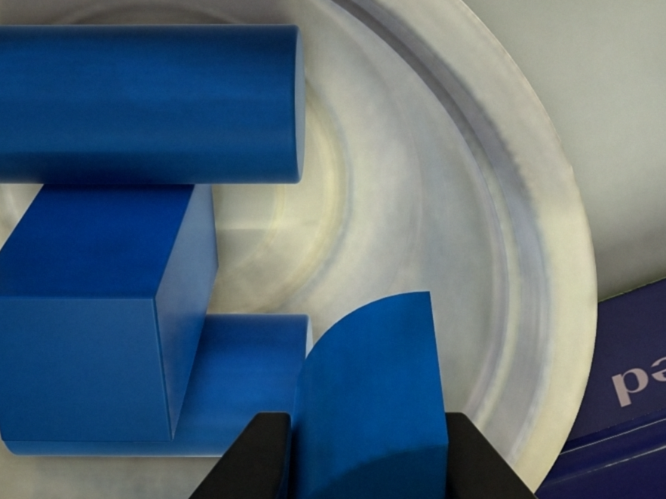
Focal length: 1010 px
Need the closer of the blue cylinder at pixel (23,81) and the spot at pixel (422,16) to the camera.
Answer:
Of the blue cylinder at pixel (23,81) and the spot at pixel (422,16), the one in front from the camera's view is the spot at pixel (422,16).
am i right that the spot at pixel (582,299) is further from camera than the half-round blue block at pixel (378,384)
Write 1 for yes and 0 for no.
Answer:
1
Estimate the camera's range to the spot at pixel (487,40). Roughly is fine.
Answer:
The z-distance from the camera to the spot at pixel (487,40) is 14 centimetres.
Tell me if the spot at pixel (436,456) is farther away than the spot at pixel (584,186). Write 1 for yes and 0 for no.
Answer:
0
